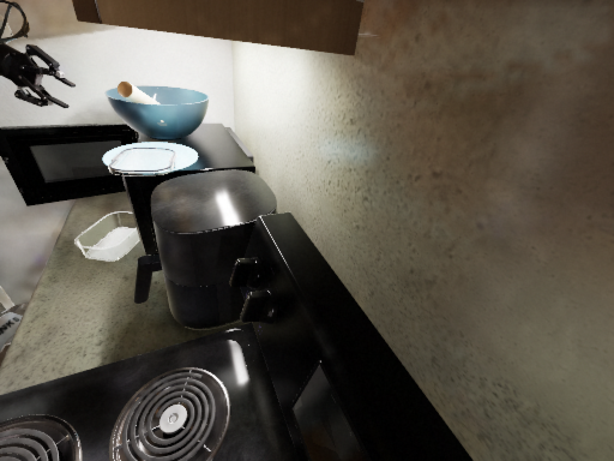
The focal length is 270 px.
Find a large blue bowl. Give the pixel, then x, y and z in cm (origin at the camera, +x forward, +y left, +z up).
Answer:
(162, 118), at (79.6, 41.8, 32.5)

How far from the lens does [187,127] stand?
0.870m

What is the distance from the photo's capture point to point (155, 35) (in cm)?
94.0

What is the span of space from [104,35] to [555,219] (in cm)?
125.1

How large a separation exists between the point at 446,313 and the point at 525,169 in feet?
0.562

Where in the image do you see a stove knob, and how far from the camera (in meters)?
(262, 305), 0.382 meters

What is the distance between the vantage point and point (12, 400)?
0.454 metres

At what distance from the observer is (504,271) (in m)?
0.248

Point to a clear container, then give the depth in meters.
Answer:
(106, 234), 0.897 meters

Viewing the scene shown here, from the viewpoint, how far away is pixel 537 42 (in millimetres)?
203

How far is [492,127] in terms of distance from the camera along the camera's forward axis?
240 mm

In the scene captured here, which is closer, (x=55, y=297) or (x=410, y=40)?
(x=410, y=40)

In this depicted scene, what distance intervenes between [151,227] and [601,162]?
0.871 meters

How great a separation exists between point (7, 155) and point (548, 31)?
1288mm

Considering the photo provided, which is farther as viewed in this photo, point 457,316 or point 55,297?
point 55,297

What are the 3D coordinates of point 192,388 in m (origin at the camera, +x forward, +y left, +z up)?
(0.490, 0.204, -0.281)

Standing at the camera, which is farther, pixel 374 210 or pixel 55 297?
pixel 55 297

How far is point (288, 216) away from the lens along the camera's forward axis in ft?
1.575

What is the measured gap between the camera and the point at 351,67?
1.327 ft

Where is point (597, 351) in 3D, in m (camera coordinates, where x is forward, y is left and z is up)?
(0.197, -0.208, -0.086)
